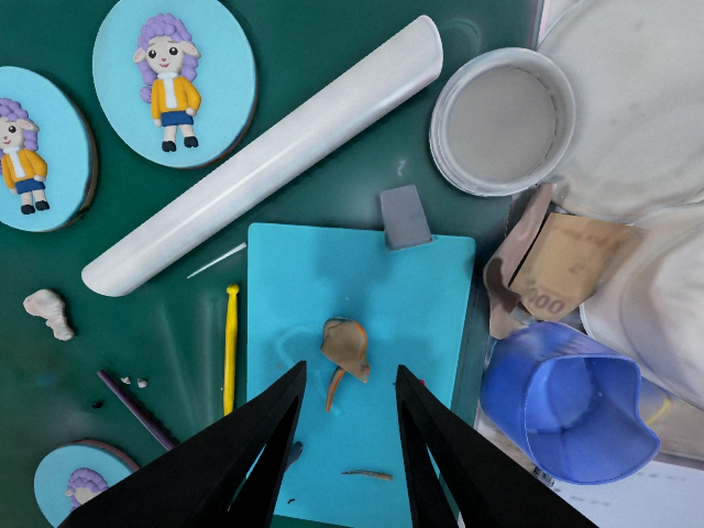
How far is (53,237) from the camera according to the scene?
0.147m

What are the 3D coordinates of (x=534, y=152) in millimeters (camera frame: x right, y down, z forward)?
(100, -61, 116)

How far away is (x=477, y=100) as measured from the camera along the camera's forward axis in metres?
0.115

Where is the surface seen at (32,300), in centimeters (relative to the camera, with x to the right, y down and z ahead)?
(-21.7, 2.5, 14.3)

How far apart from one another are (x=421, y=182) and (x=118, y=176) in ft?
0.639

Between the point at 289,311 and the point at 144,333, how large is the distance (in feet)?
0.376

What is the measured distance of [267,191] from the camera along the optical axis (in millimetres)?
116

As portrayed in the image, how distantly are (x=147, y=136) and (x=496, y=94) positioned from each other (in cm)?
20.1

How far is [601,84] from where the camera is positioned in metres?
0.113

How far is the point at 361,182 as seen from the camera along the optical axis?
5.02 inches

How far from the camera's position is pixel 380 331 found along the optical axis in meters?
0.128

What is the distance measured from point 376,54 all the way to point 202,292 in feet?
0.551

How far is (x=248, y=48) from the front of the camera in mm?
116

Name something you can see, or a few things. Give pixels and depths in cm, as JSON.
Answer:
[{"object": "brown paper money", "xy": [571, 274], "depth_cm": 12.2}, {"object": "blue plastic container", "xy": [570, 427], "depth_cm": 13.7}, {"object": "white rolling pipe", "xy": [327, 121], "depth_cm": 10.1}]

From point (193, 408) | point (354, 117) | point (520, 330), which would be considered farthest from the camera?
point (193, 408)

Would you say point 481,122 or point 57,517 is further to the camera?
point 57,517

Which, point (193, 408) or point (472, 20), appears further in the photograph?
point (193, 408)

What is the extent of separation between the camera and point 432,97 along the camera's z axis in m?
0.119
